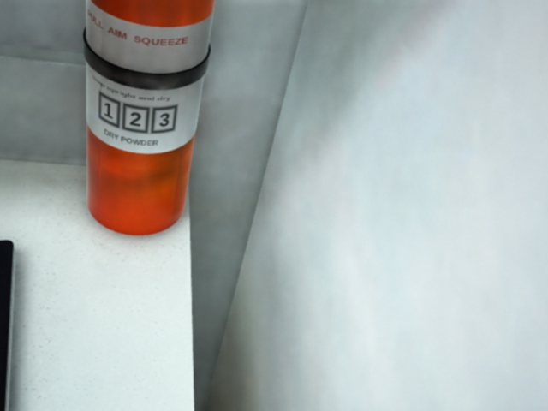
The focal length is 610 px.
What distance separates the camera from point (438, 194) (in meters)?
0.248

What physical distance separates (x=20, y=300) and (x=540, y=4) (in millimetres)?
389

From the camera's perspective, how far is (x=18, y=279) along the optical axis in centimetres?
45.7

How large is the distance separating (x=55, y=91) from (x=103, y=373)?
0.236 m

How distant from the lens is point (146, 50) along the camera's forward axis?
39.0cm

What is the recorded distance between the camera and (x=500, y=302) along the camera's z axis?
0.203m

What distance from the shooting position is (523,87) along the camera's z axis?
198 mm

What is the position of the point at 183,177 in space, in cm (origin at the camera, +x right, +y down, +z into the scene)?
(-7.3, -2.2, 49.6)

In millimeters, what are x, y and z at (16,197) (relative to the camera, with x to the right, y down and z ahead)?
(-215, -7, 514)

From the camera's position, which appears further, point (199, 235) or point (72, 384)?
point (199, 235)

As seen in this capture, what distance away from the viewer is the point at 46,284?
1.504 ft

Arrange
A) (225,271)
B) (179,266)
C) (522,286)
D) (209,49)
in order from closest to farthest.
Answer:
(522,286)
(209,49)
(179,266)
(225,271)

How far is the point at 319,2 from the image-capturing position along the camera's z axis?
0.431 meters

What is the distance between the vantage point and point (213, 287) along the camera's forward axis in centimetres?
74.2

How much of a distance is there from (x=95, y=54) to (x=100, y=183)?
4.42 inches

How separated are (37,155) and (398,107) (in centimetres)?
37.5

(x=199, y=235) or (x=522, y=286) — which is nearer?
(x=522, y=286)

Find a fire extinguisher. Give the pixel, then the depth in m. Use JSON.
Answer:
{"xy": [149, 166], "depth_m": 0.459}
